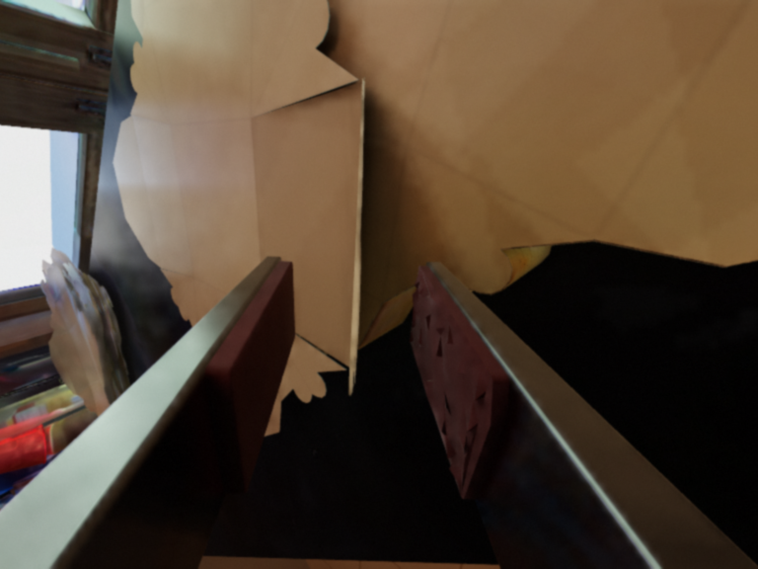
how far should the hand go to the side and up or down to be in front of the surface at 519,15
Reply in plain English. -> 51 mm to the right and 74 mm up, then it's aligned.
Check the distance from my fingertips to the surface at 639,372. Reply in plain English. -> It's 133 mm.
Lateral offset direction of the surface at 128,227 relative to the TCP: left or right? Reply in plain English. -> Left, judging by the image.
Checking: how far is the surface at 128,227 from my camera right now? Reply in plain English. -> The depth is 410 mm.
In the direction the gripper is pointing, how far off is the surface at 519,15? Reply in plain English. -> The surface at 519,15: 45 mm.
